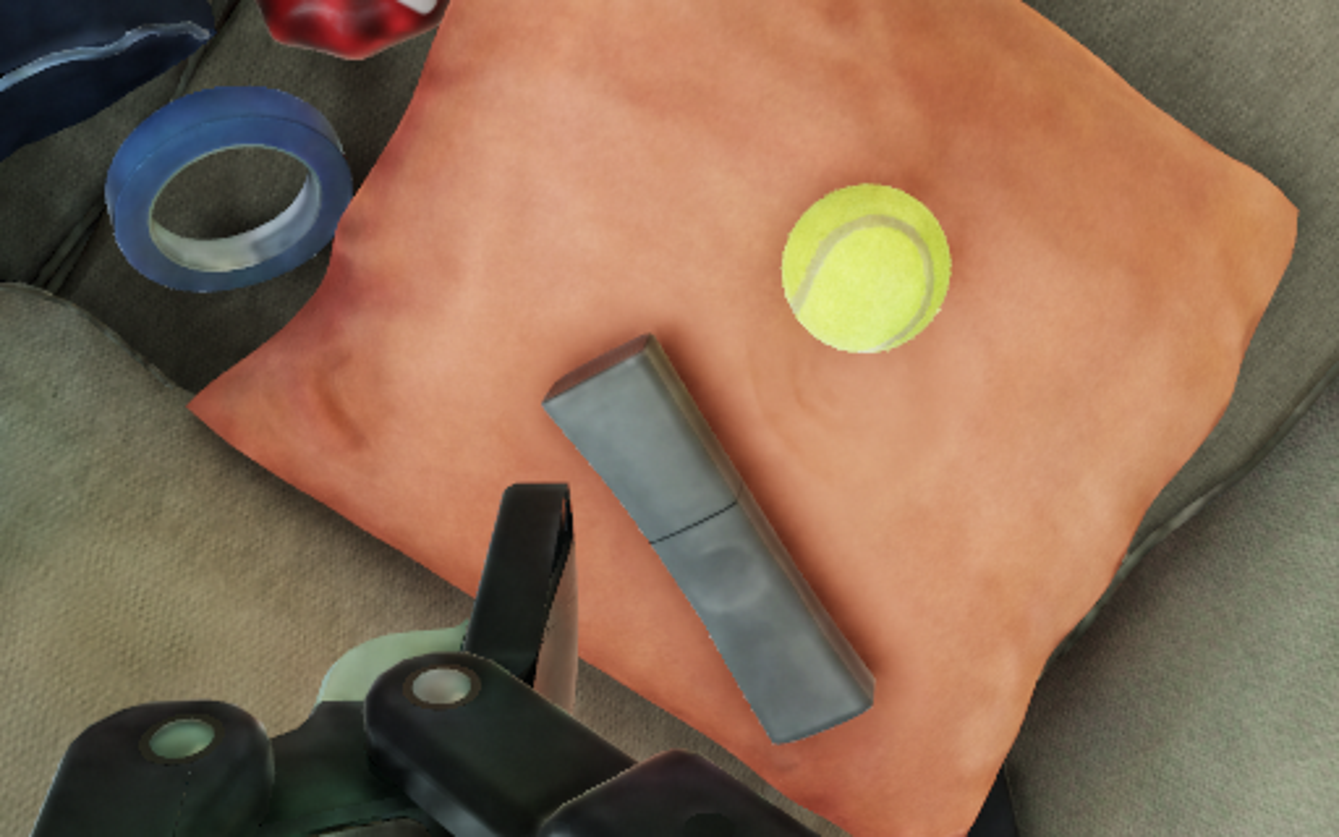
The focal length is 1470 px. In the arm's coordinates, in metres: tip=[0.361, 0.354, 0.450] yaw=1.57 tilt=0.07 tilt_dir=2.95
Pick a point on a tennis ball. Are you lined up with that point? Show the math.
Tennis ball: pixel (882, 289)
Spot straight below the gripper: (726, 94)
Error right in the picture ~ 0.054 m
Error up in the picture ~ -0.064 m
Picture right, in the arm's axes = (cos(yaw), sin(yaw)) = (cos(1.57), sin(1.57)) = (0.001, 1.000)
Picture up, in the arm's axes = (-sin(yaw), cos(yaw)) = (-1.000, 0.001)
Move = error right * picture right + error up * picture up = 0.054 * (0.001, 1.000) + (-0.064) * (-1.000, 0.001) = (0.064, 0.054) m
Target = tip + move = (0.361, 0.354) + (0.064, 0.054) = (0.425, 0.408) m
Length of the move = sqrt(0.064**2 + 0.054**2) = 0.084 m
Lined up (within 0.02 m)? 0.084 >= 0.02, so no
